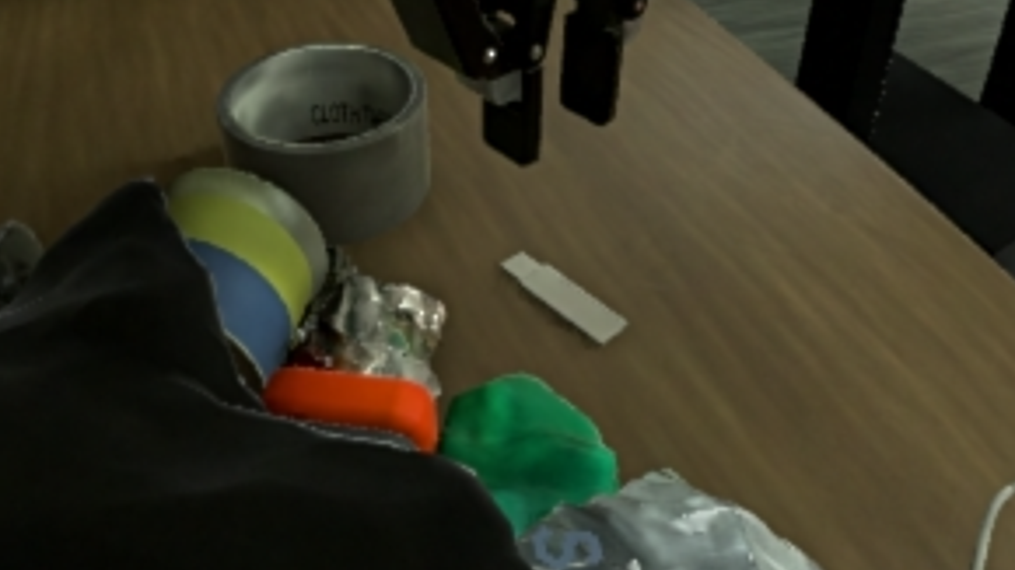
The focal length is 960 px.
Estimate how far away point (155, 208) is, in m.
0.289
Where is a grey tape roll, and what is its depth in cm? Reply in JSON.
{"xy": [379, 96], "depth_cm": 42.6}
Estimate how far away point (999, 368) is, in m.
0.338
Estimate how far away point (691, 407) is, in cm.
32.2
